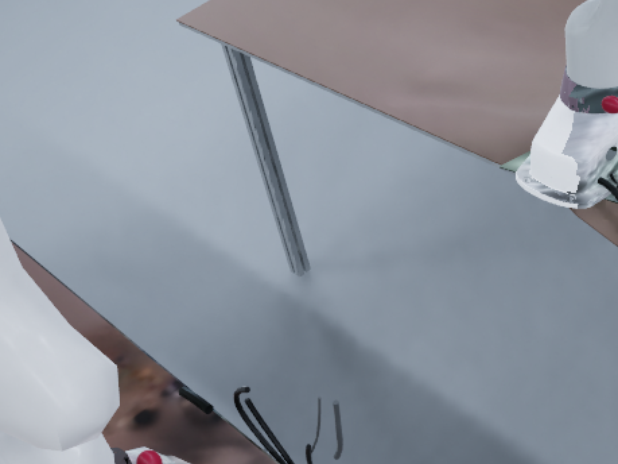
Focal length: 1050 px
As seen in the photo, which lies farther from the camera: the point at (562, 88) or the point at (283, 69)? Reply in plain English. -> In terms of distance to the camera, between the point at (562, 88) and the point at (283, 69) the larger belongs to the point at (283, 69).
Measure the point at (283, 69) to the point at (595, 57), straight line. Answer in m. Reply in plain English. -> The actual distance between the point at (283, 69) and the point at (595, 57) is close to 0.73 m.
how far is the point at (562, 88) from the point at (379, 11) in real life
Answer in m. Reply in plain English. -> As the crow flies, the point at (379, 11) to the point at (562, 88) is 0.64 m.
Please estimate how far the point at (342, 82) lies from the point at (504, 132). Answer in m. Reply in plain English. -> The Euclidean distance from the point at (342, 82) to the point at (504, 132) measures 0.36 m.
